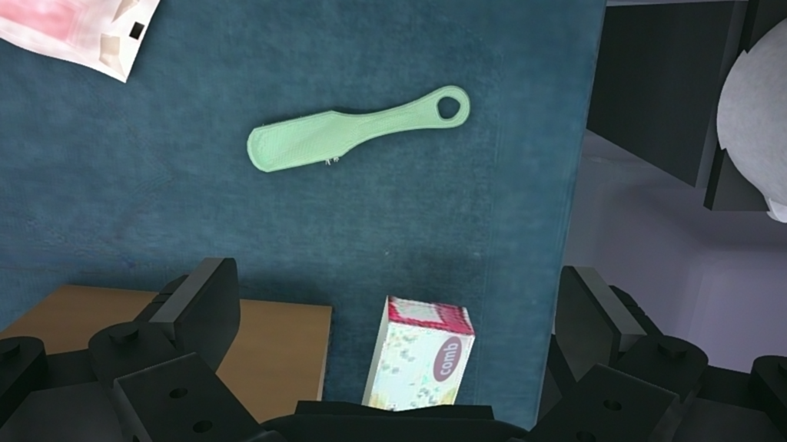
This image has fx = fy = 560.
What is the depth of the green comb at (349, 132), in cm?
41.1
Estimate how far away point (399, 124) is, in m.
0.410
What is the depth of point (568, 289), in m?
0.139
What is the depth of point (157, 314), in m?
0.113
